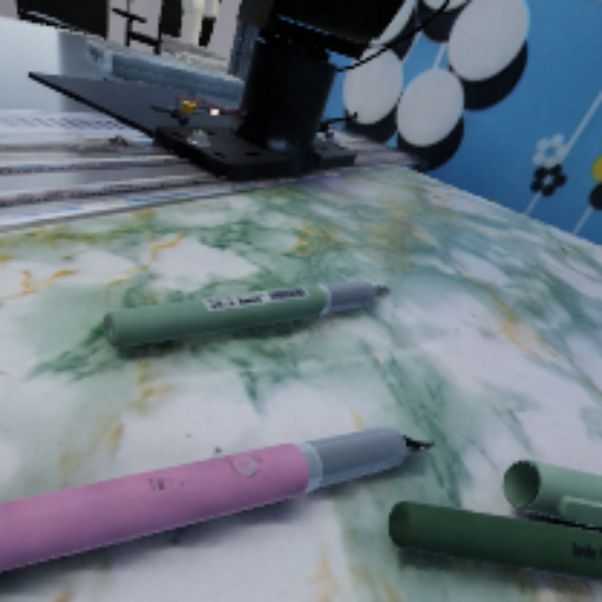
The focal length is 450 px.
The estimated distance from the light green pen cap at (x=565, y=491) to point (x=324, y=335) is 84 millimeters.
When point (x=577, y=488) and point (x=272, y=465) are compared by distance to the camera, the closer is point (x=272, y=465).
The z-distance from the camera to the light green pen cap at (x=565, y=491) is 109 millimeters.
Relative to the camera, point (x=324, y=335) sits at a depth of 163 millimeters.
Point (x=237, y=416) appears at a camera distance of 109 millimeters.
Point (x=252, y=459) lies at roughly 83 millimeters from the camera.
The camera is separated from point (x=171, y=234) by 197 millimeters.
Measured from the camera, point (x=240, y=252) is 205 millimeters away.
